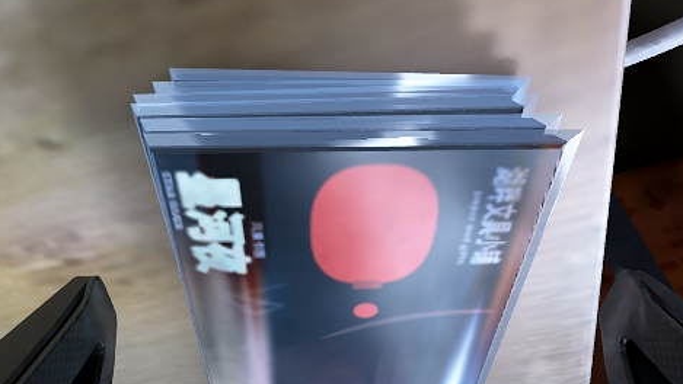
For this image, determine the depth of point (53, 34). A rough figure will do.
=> 11 cm.
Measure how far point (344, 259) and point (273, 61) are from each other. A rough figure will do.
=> 5 cm.
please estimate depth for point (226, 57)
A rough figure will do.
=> 12 cm.
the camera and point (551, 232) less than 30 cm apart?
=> Yes.
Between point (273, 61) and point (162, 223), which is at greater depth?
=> Point (162, 223).
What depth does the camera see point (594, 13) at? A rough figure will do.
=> 12 cm.
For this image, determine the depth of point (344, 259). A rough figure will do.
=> 12 cm.
